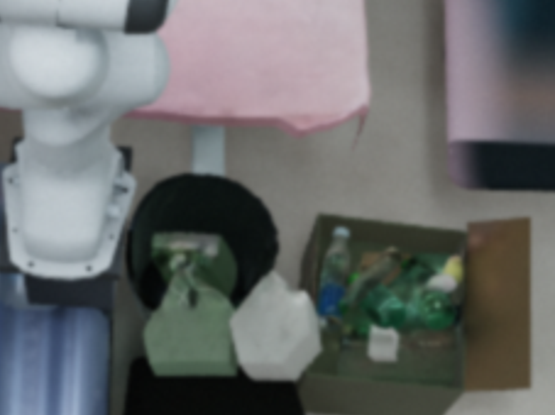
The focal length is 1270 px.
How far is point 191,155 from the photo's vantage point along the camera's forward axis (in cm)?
273.1

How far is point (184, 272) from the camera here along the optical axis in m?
2.261

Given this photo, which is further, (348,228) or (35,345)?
(348,228)

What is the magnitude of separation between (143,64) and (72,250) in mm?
358

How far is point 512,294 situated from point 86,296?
803 mm

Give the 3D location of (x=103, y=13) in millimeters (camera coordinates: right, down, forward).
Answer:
(-166, -187, 1244)

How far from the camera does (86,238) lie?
5.861 ft

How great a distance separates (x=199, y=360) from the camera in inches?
89.17

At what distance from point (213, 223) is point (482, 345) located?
59.7cm

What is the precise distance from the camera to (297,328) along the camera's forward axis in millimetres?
2269

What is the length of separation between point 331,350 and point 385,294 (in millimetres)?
155

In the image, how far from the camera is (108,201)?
5.979 ft

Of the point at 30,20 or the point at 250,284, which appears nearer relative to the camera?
the point at 30,20

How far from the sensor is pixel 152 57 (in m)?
1.555

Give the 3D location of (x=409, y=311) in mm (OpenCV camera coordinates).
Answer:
(256, 201, 2449)

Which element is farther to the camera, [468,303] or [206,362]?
[468,303]

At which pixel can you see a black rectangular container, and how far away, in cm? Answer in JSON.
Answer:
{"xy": [206, 391], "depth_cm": 230.4}

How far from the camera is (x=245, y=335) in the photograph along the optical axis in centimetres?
226.5
